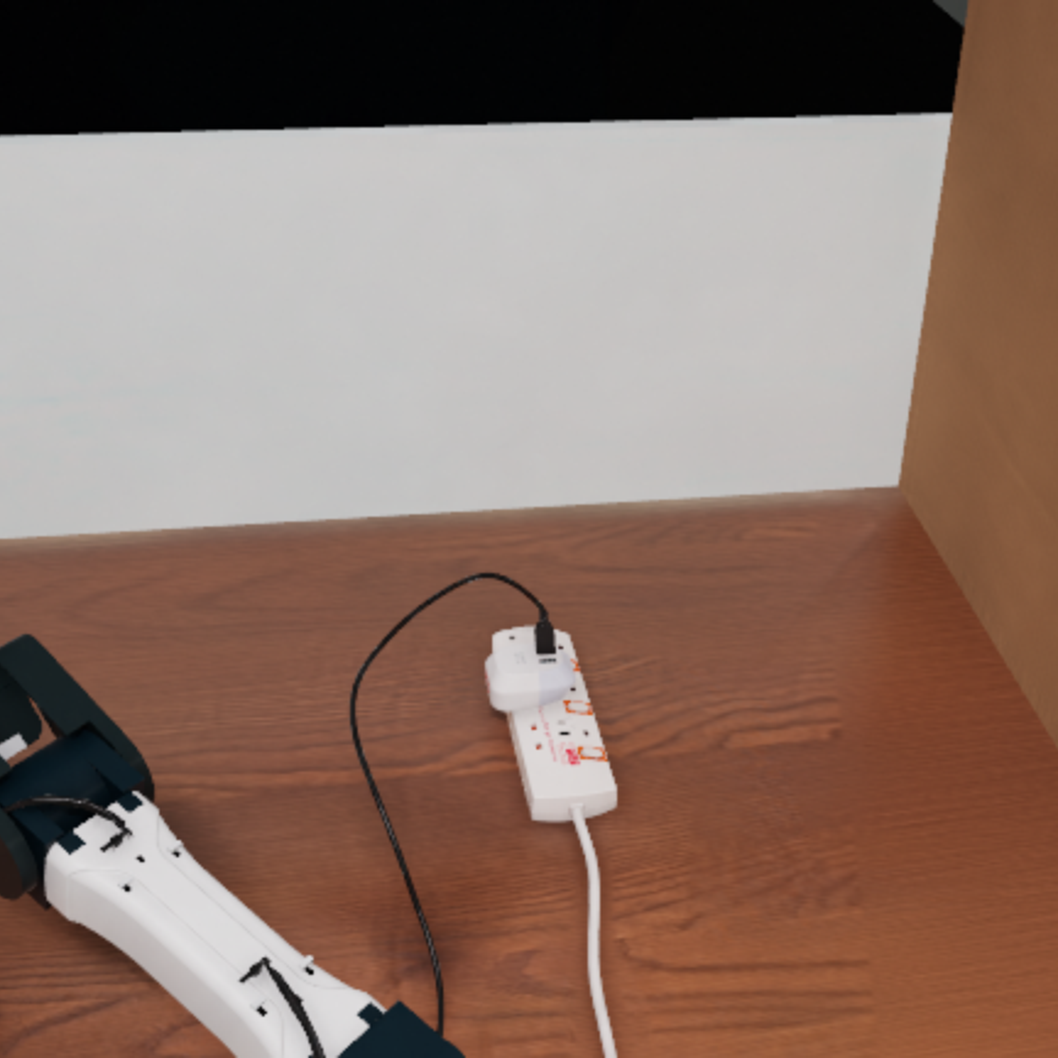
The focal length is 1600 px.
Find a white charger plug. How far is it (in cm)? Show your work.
Pixel: (510, 677)
Opposite edges: (487, 681), (572, 670)
Apparent span = sqrt((572 - 487)^2 + (681 - 670)^2) = 86 px
True span ≈ 6.7 cm
Depth = focal length * true span / apparent span = 1600 * 6.7 / 86 = 124.7 cm
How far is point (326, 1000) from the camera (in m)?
0.82
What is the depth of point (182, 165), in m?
1.30
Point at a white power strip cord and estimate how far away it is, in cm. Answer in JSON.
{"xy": [603, 1020], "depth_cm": 103.7}
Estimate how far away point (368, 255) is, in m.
1.38
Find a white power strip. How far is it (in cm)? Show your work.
Pixel: (559, 784)
Opposite edges: (512, 741), (595, 717)
Apparent span = sqrt((595 - 512)^2 + (741 - 717)^2) = 86 px
True span ≈ 7.0 cm
Depth = focal length * true span / apparent span = 1600 * 7.0 / 86 = 130.2 cm
